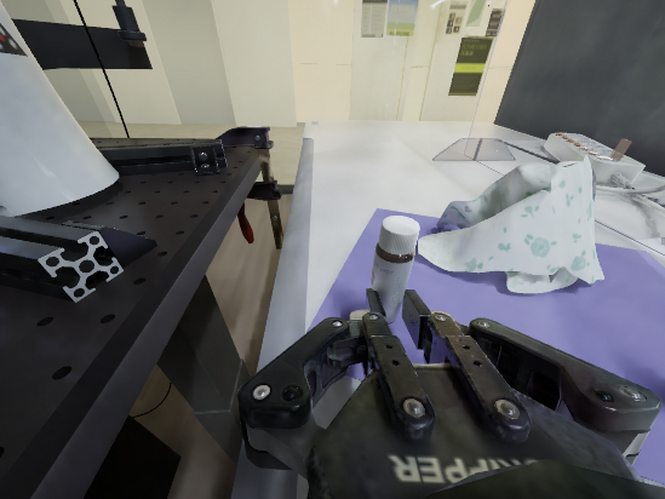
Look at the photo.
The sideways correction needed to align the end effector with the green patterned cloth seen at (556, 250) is 150 millimeters to the right.
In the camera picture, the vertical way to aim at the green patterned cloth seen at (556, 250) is up.
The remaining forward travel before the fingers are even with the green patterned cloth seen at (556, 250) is 52 millimeters.
